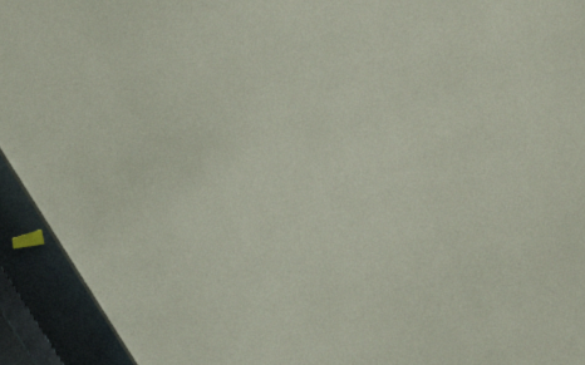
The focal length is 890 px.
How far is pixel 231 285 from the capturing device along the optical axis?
8.28 inches

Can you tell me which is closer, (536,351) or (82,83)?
(82,83)

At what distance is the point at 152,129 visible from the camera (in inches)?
7.84

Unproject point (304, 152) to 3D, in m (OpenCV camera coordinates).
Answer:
(0.003, -0.007, 0.212)

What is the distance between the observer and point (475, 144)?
228 mm

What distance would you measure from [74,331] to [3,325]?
1.429ft

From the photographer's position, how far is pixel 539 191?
0.24 metres

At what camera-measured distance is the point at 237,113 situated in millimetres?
205

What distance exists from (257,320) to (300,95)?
5.5 cm

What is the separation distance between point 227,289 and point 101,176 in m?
0.04

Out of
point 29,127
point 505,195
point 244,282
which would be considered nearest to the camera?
point 29,127

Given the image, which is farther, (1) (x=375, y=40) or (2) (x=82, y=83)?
(1) (x=375, y=40)

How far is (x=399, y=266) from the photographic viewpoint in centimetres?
22.5

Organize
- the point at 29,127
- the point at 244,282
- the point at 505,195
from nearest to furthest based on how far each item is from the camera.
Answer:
the point at 29,127 → the point at 244,282 → the point at 505,195

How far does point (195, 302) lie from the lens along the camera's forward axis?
208 mm

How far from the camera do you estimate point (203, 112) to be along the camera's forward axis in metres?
0.20

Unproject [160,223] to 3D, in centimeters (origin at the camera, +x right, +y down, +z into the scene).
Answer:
(-3.0, 0.9, 20.2)

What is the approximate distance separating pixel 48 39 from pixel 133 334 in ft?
0.23

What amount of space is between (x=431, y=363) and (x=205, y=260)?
0.07 meters

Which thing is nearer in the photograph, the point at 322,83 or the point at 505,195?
the point at 322,83

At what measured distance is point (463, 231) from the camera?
23.0 cm

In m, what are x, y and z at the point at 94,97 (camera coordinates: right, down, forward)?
(-0.043, -0.019, 0.194)

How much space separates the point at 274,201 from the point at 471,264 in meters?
0.06
